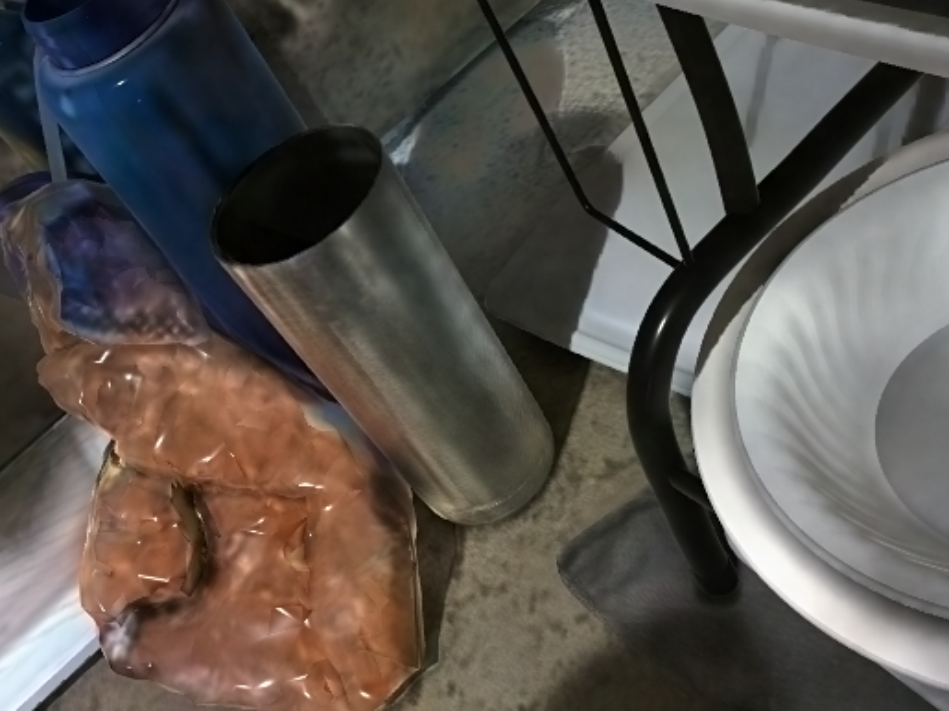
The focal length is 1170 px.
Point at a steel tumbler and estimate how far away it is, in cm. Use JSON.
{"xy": [384, 268], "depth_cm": 44.1}
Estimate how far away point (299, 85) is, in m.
0.762
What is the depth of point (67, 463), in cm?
70.1
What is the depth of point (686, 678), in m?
0.448
